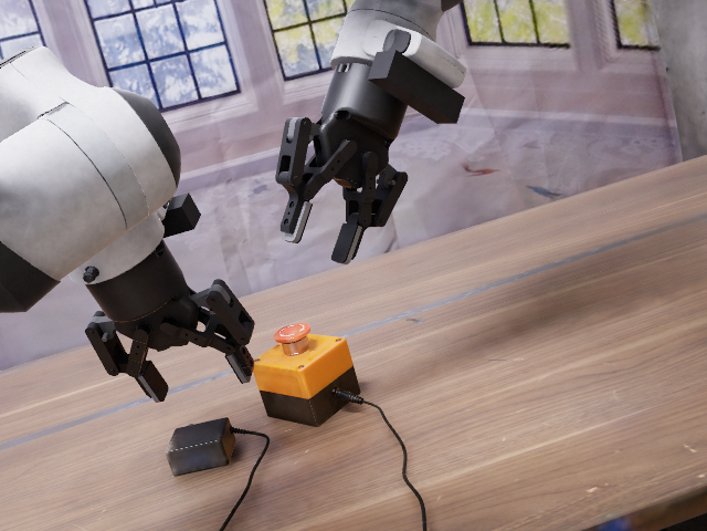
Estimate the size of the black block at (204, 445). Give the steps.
Actual size: about 7.0 cm
Opposite edges: (164, 454), (235, 439)
Apparent size = sqrt((235 - 164)^2 + (454 - 439)^2) = 73 px
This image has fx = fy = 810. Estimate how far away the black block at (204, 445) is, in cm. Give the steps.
Distance = focal length * actual size / apparent size = 810 * 7.0 / 73 = 77.7 cm
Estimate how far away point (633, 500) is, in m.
0.577
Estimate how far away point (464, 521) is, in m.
0.603
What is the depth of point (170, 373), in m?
1.025
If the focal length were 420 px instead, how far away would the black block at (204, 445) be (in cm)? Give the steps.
Distance = focal length * actual size / apparent size = 420 * 7.0 / 73 = 40.3 cm
